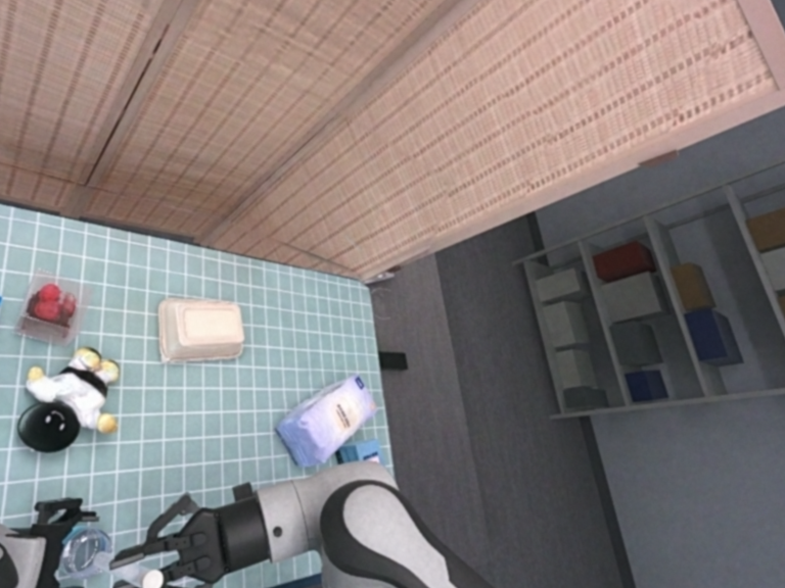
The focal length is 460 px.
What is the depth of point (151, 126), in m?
1.202
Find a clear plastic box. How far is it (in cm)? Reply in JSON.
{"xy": [59, 308], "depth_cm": 70.5}
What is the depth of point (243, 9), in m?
0.915
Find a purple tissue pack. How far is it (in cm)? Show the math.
Location: (332, 407)
Edges: (286, 449), (370, 396)
Span in the image = √((370 − 286)² + (449 − 396)²) = 99 px
True span ≈ 22.8 cm
Distance from the camera = focal length × true span / span in the image = 460 × 22.8 / 99 = 105.9 cm
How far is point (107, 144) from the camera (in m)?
1.246
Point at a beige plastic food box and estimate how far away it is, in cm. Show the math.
Location: (201, 339)
Edges: (161, 329), (243, 329)
Span in the image = 243 − 161 = 82 px
True span ≈ 15.9 cm
Distance from the camera = focal length × true span / span in the image = 460 × 15.9 / 82 = 89.2 cm
